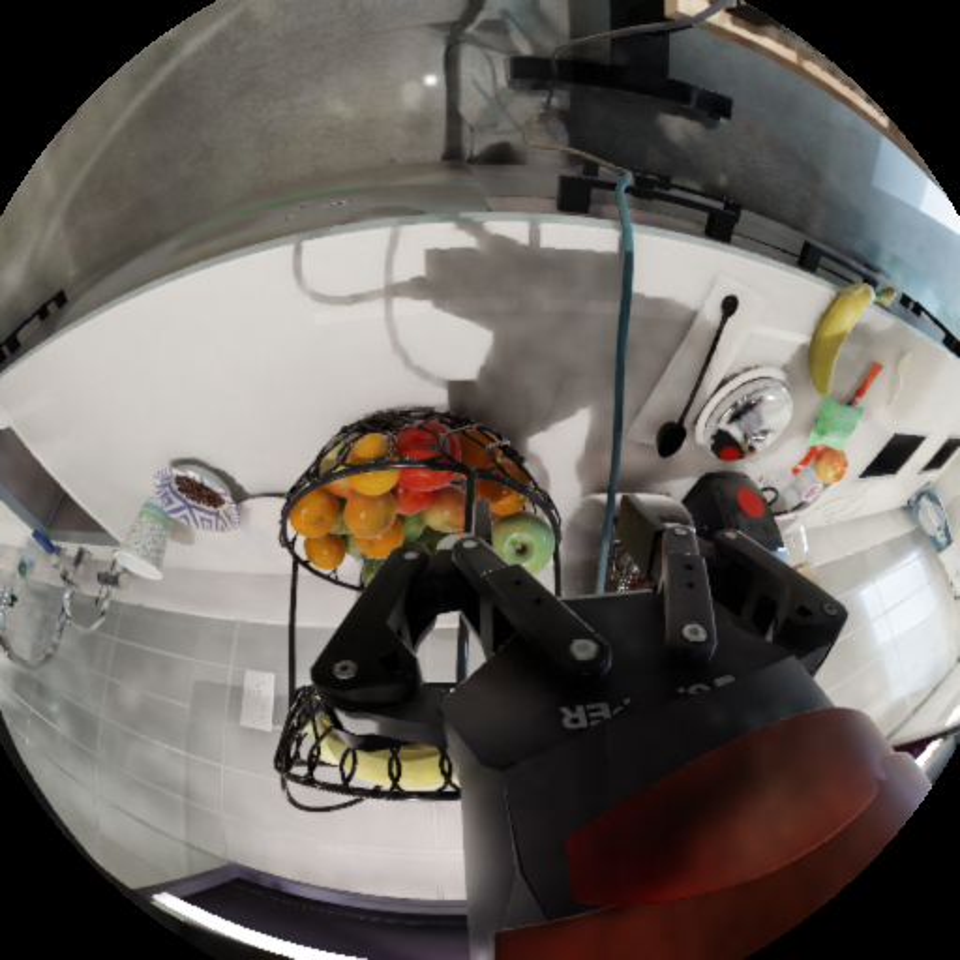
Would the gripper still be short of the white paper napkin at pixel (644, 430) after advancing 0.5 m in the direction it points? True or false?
False

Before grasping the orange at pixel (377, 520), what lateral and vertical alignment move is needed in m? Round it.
The offset is 0.13 m left and 0.08 m down.

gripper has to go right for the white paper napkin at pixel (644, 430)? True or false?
True

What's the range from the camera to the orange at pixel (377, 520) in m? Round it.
It's 0.33 m away.

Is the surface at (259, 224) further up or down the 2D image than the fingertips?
The surface at (259, 224) is further up in the 2D image.

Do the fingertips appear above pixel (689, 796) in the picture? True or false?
True.

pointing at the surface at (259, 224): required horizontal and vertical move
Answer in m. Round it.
0.25 m left and 0.22 m up should do it.

